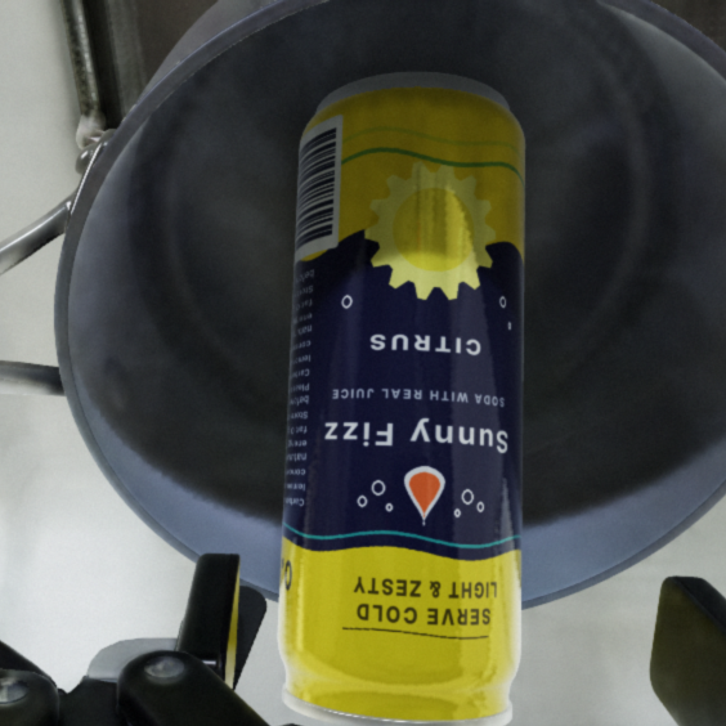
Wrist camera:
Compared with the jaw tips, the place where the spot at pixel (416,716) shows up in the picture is lower.
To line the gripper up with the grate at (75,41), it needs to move 9.3 centimetres to the left.
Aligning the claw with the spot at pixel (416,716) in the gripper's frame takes 0.1 centimetres to the left and 3.3 centimetres down.
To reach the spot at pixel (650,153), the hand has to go right.
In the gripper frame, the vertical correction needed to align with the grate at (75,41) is 11.8 centimetres up.
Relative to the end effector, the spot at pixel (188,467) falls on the left.
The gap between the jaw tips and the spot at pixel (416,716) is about 3.5 centimetres.
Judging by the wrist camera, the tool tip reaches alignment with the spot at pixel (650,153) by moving up.
